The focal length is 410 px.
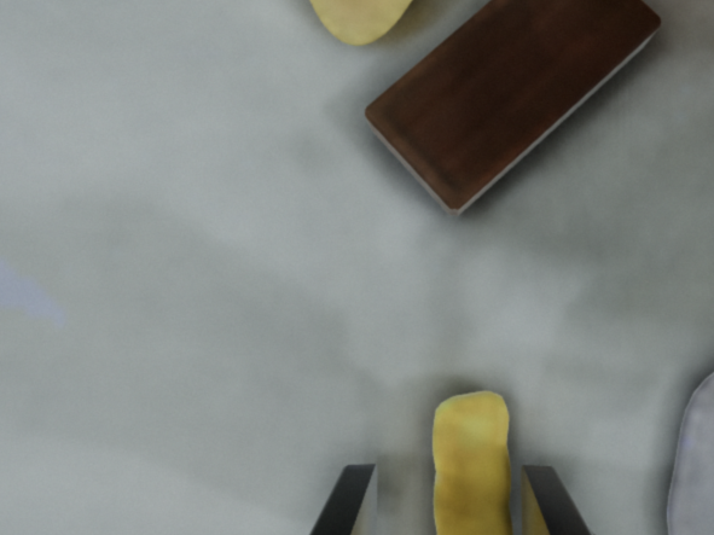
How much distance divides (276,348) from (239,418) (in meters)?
0.018

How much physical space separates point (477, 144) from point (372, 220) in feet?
0.104

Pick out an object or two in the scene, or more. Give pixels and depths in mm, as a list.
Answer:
- brown bar (552,68): 82 mm

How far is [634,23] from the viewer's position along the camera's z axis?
0.078m

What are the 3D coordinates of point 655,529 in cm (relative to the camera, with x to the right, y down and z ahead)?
(6.8, 5.9, 8.3)

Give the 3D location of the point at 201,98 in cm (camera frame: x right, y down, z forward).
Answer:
(-3.7, -4.5, 11.4)

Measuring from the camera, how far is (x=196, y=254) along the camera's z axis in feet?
0.366

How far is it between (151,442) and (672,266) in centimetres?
13.0

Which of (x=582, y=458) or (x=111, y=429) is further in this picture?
(x=111, y=429)

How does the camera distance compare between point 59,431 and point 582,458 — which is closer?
point 582,458

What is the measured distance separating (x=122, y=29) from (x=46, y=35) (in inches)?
0.81

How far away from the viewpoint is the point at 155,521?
0.361ft

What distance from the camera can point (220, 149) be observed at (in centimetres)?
11.2

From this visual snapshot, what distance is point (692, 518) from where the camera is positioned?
0.251 ft

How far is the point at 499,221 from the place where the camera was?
94mm

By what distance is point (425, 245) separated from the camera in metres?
0.098

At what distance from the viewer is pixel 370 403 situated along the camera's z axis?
9.9 centimetres
